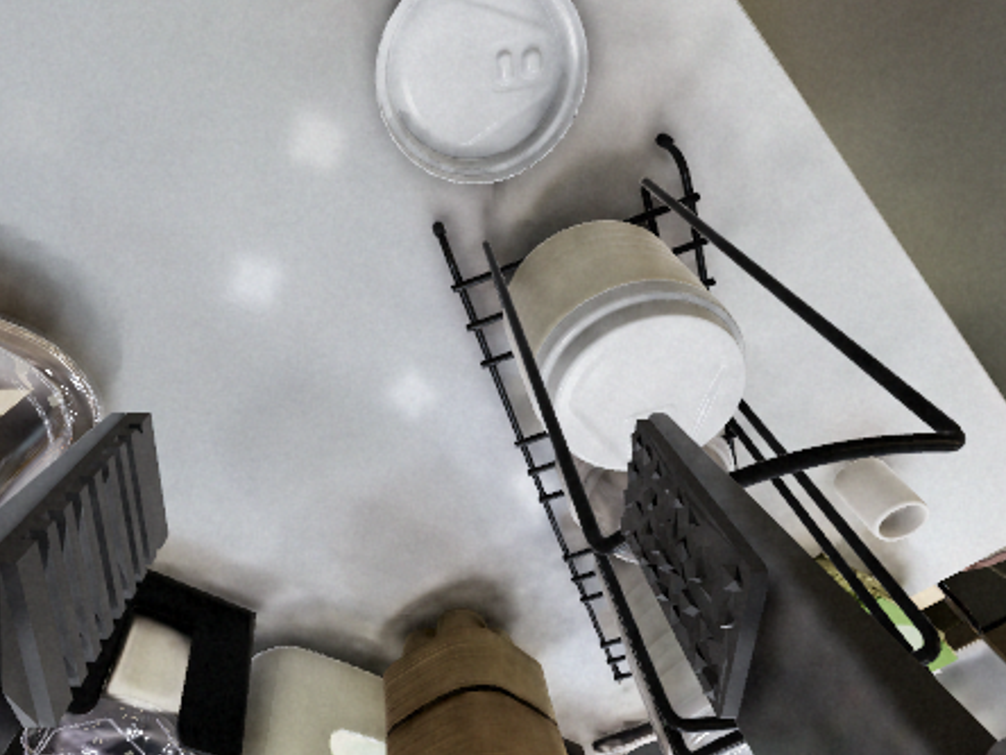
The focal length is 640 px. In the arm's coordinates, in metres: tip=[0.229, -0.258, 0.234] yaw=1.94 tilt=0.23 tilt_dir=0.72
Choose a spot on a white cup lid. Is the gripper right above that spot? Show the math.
White cup lid: at (492, 94)
Going straight down, the gripper lands at: (364, 137)
Gap right in the image ≈ 0.060 m
Gap up in the image ≈ 0.020 m
Image right, in the arm's axes = (cos(yaw), sin(yaw)) = (cos(1.94), sin(1.94)) = (-0.361, 0.933)
Image up, in the arm's axes = (-sin(yaw), cos(yaw)) = (-0.933, -0.361)
Move = gap right × image right + gap up × image up = 0.060 × (-0.361, 0.933) + 0.020 × (-0.933, -0.361) = (-0.040, 0.049) m
Target = tip + move = (0.229, -0.258) + (-0.040, 0.049) = (0.189, -0.209) m
Distance to move = √((-0.040)² + 0.049²) = 0.063 m
Lined up (within 0.02 m)? 0.063 ≥ 0.02, so no
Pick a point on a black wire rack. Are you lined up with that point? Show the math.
Black wire rack: at (932, 413)
Going straight down, the gripper lands at: (364, 137)
Gap right in the image ≈ 0.125 m
Gap up in the image ≈ -0.013 m
Image right, in the arm's axes = (cos(yaw), sin(yaw)) = (cos(1.94), sin(1.94)) = (-0.361, 0.933)
Image up, in the arm's axes = (-sin(yaw), cos(yaw)) = (-0.933, -0.361)
Move = gap right × image right + gap up × image up = 0.125 × (-0.361, 0.933) + (-0.013) × (-0.933, -0.361) = (-0.033, 0.121) m
Target = tip + move = (0.229, -0.258) + (-0.033, 0.121) = (0.196, -0.137) m
Distance to move = √((-0.033)² + 0.121²) = 0.125 m
Lined up (within 0.02 m)? 0.125 ≥ 0.02, so no
